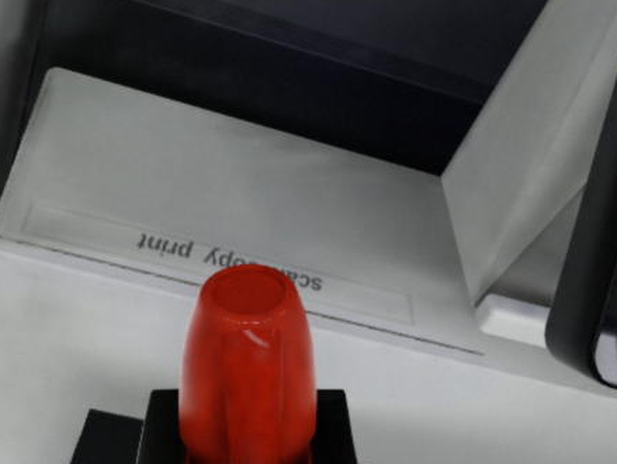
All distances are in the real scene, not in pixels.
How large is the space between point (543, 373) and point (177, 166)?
4.85 inches

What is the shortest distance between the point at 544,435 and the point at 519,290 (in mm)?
45

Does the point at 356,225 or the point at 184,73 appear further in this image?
the point at 184,73

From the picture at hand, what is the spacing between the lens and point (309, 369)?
0.124 m

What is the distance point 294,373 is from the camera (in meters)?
0.121

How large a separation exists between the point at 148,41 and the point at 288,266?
138 millimetres

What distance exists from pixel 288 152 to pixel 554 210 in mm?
88

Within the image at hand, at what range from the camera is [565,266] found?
200mm

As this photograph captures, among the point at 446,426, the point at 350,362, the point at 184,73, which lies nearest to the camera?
the point at 350,362

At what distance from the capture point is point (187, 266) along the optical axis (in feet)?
0.754

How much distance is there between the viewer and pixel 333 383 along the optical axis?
24.6 centimetres

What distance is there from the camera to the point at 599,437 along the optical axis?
0.877ft

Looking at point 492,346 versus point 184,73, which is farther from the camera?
point 184,73

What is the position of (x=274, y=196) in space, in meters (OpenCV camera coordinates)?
(-0.011, -0.011, 0.265)

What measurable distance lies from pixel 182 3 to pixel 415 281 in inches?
5.88

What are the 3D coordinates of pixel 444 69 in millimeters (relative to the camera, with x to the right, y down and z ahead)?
(56, -67, 357)

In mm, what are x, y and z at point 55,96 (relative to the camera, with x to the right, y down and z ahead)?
(-79, -42, 261)

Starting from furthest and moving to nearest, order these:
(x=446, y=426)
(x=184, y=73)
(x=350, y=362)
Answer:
(x=184, y=73)
(x=446, y=426)
(x=350, y=362)

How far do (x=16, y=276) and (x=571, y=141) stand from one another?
15.3 centimetres

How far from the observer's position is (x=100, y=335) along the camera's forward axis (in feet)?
0.753

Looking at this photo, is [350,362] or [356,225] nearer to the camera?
[350,362]

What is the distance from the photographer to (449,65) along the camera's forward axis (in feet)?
1.170

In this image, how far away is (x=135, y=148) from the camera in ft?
0.843
